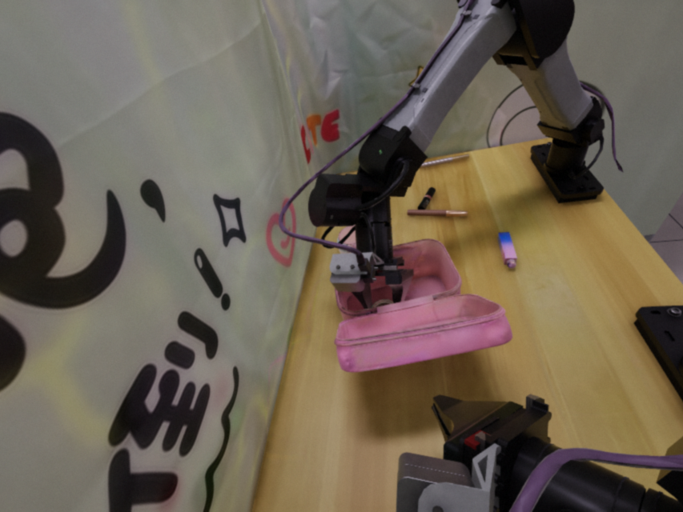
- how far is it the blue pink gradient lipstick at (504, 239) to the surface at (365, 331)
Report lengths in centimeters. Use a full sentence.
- Between the blue pink gradient lipstick at (504, 239) and the surface at (365, 331), the distance is 34.0 centimetres.
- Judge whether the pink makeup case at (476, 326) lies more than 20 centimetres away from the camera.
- Yes
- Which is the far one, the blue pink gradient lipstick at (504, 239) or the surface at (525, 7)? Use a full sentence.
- Comparing how far the blue pink gradient lipstick at (504, 239) and the surface at (525, 7) are from the camera, the farther is the blue pink gradient lipstick at (504, 239).
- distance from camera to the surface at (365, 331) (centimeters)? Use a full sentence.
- The surface at (365, 331) sits 44.2 centimetres from the camera.
